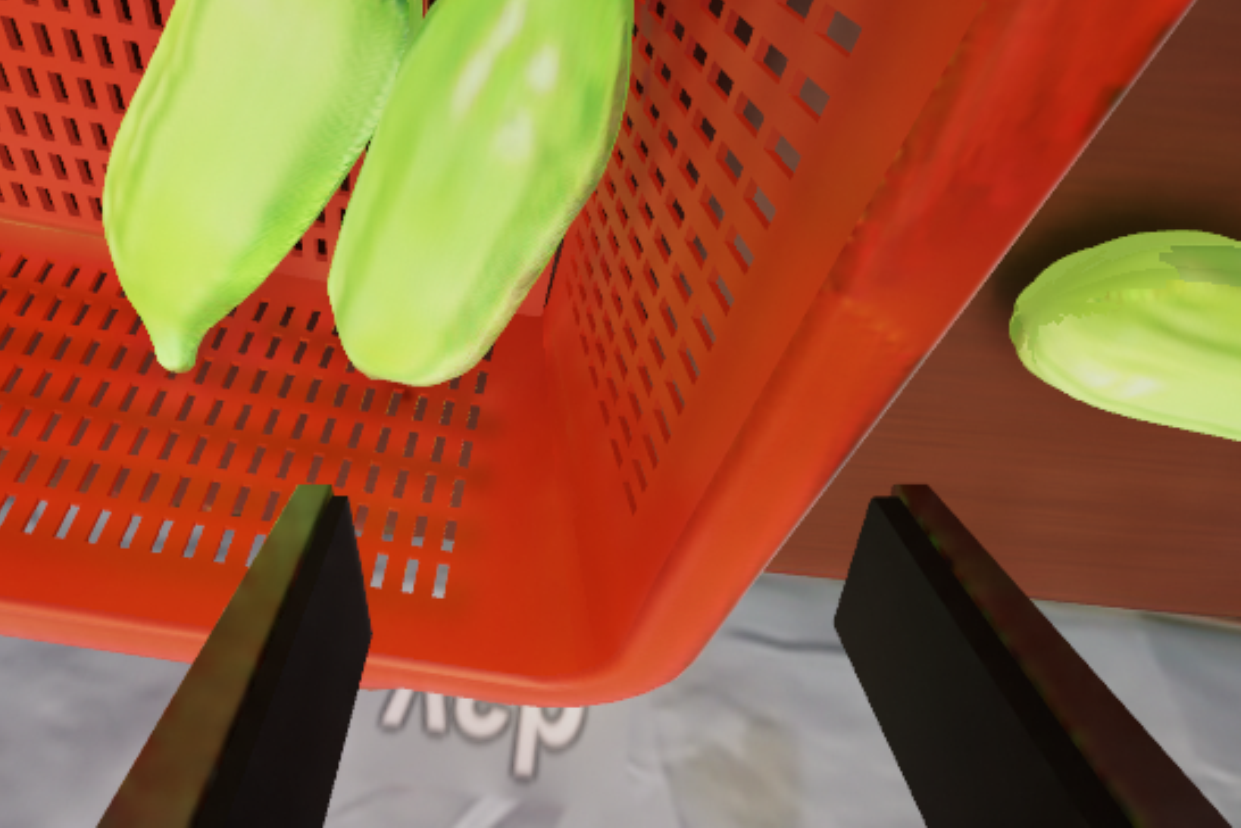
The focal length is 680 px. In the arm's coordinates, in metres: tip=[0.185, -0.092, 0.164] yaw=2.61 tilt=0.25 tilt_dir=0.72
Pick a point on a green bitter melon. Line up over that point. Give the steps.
Green bitter melon: pixel (1203, 308)
Spot straight below the gripper: (609, 209)
Gap right in the image: about 0.140 m
Gap up in the image: about -0.021 m
Image right, in the arm's axes = (cos(yaw), sin(yaw)) = (cos(2.61), sin(2.61)) = (-0.862, 0.507)
Image up, in the arm's axes = (-sin(yaw), cos(yaw)) = (-0.507, -0.862)
Move = gap right * image right + gap up * image up = 0.140 * (-0.862, 0.507) + (-0.021) * (-0.507, -0.862) = (-0.110, 0.089) m
New position = tip + move = (0.185, -0.092) + (-0.110, 0.089) = (0.075, -0.003) m
Length of the move = sqrt((-0.110)^2 + 0.089^2) = 0.141 m
Lined up before moving (within 0.02 m)? 0.141 >= 0.02, so no
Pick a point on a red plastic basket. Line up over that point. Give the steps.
Red plastic basket: pixel (867, 201)
Spot straight below the gripper: (609, 209)
Gap right in the image: about 0.025 m
Gap up in the image: about 0.040 m
Image right, in the arm's axes = (cos(yaw), sin(yaw)) = (cos(2.61), sin(2.61)) = (-0.862, 0.507)
Image up, in the arm's axes = (-sin(yaw), cos(yaw)) = (-0.507, -0.862)
Move = gap right * image right + gap up * image up = 0.025 * (-0.862, 0.507) + 0.040 * (-0.507, -0.862) = (-0.042, -0.022) m
New position = tip + move = (0.185, -0.092) + (-0.042, -0.022) = (0.143, -0.114) m
Length of the move = sqrt((-0.042)^2 + (-0.022)^2) = 0.047 m
Lined up before moving (within 0.02 m)? 0.047 >= 0.02, so no
